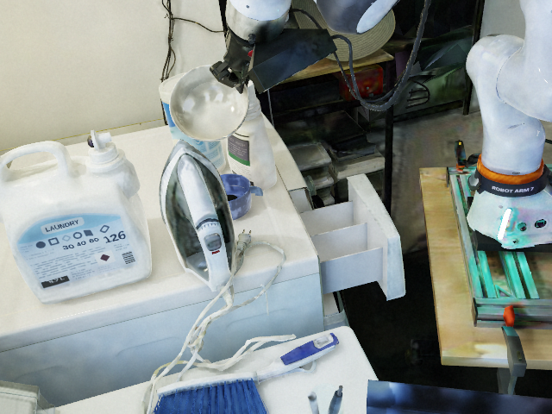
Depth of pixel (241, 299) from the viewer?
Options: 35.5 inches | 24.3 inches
35.5 inches
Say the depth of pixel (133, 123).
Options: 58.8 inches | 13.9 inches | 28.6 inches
58.8 inches
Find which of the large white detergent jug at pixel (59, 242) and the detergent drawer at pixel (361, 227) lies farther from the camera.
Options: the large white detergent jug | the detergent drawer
the detergent drawer
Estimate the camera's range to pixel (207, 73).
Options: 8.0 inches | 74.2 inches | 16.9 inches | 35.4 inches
35.4 inches
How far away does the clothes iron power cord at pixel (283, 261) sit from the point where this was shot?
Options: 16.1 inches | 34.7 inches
34.7 inches
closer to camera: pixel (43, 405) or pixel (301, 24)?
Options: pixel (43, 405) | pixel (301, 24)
pixel (43, 405)
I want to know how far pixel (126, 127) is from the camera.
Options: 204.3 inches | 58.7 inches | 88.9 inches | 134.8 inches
58.7 inches
